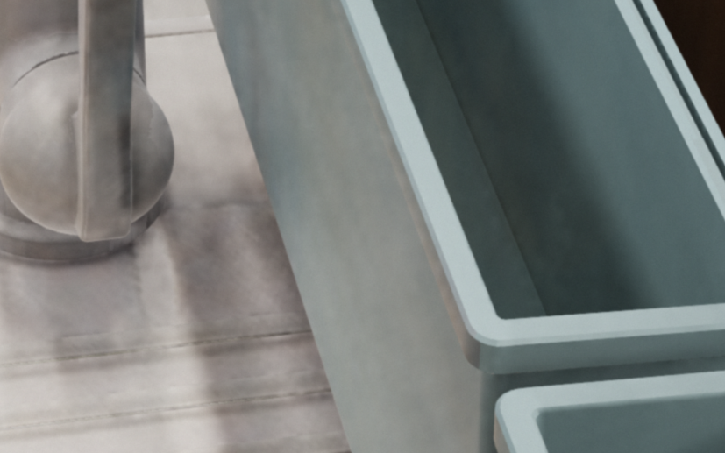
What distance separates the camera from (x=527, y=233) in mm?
470

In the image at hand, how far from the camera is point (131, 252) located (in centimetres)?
60.9

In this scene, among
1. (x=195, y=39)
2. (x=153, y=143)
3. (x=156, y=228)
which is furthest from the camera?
(x=195, y=39)

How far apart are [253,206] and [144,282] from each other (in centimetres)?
3.6

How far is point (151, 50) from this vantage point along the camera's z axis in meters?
0.664

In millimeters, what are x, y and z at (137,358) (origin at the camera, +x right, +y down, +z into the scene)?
(-49, 29, 584)

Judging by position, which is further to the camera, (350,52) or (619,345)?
(350,52)

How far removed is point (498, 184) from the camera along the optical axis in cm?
48.5

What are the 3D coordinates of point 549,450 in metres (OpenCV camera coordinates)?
(0.025, 0.029, 0.356)

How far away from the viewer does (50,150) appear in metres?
0.553

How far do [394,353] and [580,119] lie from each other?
0.048m

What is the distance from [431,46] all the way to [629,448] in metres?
0.179

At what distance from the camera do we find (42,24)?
1.871ft

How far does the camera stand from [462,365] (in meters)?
0.385

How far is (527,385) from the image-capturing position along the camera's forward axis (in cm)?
37.3

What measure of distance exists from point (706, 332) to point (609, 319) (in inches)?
0.51

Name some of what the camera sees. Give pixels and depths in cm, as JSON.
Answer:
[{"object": "tap lever", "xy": [93, 159], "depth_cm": 54.4}]

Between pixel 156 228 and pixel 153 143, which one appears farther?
pixel 156 228
